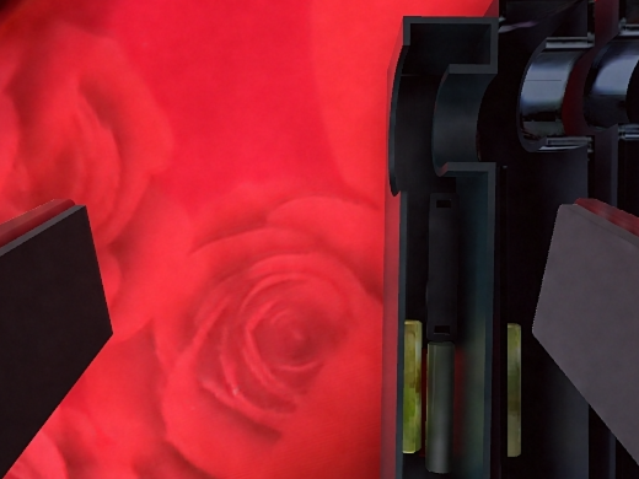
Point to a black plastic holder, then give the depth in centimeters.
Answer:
[429,89], 14.4 centimeters

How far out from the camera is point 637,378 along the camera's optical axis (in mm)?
66

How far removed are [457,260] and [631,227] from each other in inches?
2.42

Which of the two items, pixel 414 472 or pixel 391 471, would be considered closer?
pixel 391 471

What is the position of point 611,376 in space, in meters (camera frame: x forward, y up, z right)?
(0.071, -0.021, 0.045)

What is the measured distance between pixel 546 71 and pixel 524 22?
0.014 m

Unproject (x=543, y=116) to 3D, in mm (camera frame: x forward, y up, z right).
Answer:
(130, 32, 60)

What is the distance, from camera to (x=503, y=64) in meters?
0.144

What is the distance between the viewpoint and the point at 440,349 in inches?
5.09

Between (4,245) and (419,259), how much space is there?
0.103m

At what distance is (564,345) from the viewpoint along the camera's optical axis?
85mm

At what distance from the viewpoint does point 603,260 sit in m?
0.075

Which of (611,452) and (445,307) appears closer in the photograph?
(611,452)

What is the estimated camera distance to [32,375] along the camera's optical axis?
2.76 inches

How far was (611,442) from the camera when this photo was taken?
0.356 feet

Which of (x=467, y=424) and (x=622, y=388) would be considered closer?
(x=622, y=388)

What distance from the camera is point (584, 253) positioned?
8.1cm

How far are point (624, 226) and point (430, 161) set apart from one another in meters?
0.071
